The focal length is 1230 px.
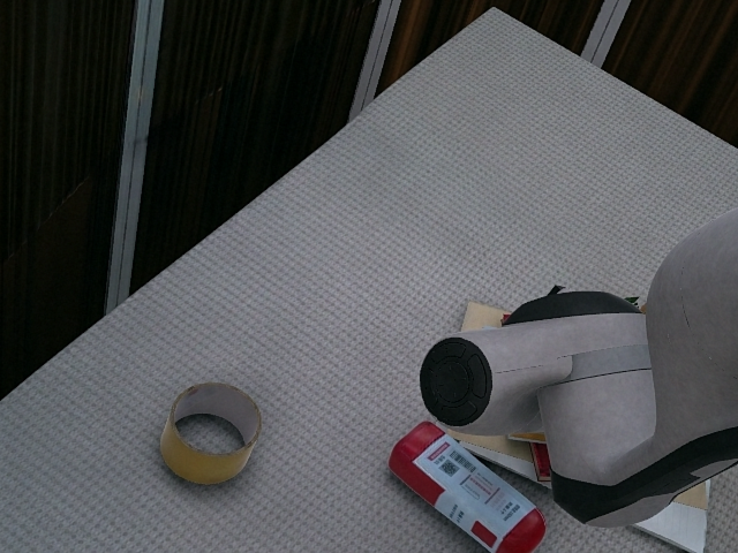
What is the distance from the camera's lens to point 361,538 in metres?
1.130

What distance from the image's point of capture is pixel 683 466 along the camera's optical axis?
2.604ft

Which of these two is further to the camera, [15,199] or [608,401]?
[15,199]

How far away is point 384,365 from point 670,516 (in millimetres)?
324

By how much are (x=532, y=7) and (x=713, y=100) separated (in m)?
0.418

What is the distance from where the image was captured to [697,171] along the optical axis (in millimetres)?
1634

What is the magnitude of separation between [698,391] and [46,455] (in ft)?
2.048

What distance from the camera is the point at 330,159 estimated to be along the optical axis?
1484mm

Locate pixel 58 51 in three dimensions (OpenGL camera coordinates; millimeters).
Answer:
(-321, 233, -1266)

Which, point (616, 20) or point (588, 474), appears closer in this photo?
point (588, 474)

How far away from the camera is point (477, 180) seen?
59.82 inches

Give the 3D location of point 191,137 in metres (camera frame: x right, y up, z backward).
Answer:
(-0.245, 0.193, -1.701)

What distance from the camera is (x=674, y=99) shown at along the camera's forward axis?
2248 millimetres

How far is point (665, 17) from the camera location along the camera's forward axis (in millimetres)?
2135

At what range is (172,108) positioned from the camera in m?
1.619

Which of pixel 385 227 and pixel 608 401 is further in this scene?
pixel 385 227

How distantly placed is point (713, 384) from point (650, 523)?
1.674ft
